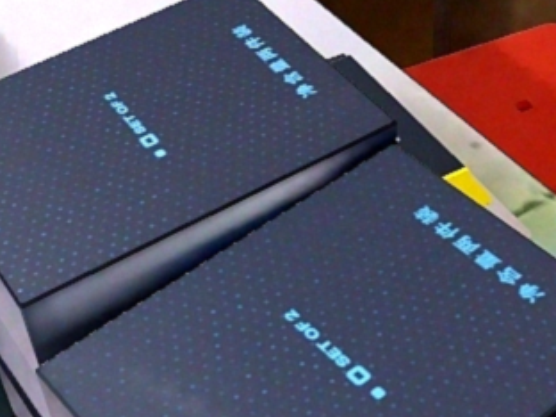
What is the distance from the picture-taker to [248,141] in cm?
50.8

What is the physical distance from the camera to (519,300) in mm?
440

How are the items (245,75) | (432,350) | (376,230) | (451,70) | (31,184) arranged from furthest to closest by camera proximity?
(451,70), (245,75), (31,184), (376,230), (432,350)

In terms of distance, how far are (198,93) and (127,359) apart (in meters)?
0.14

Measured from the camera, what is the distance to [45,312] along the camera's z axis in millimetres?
462

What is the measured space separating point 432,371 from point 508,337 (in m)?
0.03

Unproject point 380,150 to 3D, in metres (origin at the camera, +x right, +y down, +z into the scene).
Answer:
(0.041, -0.023, 0.514)

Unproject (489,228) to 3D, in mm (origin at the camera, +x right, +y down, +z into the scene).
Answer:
(77, 7, 464)

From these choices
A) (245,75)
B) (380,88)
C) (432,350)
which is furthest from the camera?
(380,88)

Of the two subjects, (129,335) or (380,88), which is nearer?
(129,335)

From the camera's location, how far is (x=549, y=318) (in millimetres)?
433

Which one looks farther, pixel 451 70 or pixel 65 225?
pixel 451 70

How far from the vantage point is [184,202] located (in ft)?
1.59

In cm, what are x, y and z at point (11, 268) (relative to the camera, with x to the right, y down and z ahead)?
(-9.9, 2.2, 46.7)

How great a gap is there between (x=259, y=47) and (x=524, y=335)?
0.19 meters

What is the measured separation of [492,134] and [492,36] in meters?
0.58

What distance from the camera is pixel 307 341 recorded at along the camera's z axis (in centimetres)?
43.3

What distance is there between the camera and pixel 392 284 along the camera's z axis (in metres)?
0.45

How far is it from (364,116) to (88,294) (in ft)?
0.44

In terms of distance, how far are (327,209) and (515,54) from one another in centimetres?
113.7

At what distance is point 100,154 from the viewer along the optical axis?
0.51m

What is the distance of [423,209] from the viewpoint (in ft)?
1.55

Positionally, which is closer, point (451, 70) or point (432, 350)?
point (432, 350)
